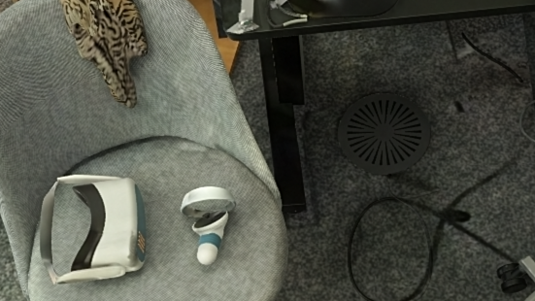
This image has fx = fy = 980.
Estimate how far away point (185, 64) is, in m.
1.74
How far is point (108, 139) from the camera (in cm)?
184.1
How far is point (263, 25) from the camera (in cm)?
160.2
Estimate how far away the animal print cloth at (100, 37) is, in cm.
166.1
